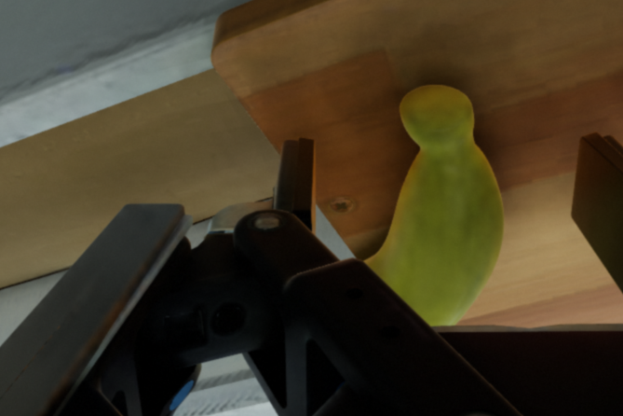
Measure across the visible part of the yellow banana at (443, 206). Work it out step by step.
Physical size ≈ 2.5 cm
Edges: (398, 196), (503, 221)
Apparent size = √((503 - 398)² + (221 - 196)²) = 108 px
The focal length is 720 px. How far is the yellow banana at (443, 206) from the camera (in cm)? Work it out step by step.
Depth = focal length × physical size / apparent size = 720 × 2.5 / 108 = 16.7 cm
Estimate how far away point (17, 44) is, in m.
0.206
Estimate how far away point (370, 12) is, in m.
0.152
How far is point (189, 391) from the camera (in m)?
0.119
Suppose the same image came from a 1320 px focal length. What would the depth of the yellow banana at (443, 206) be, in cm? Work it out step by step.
Depth = focal length × physical size / apparent size = 1320 × 2.5 / 108 = 30.6 cm
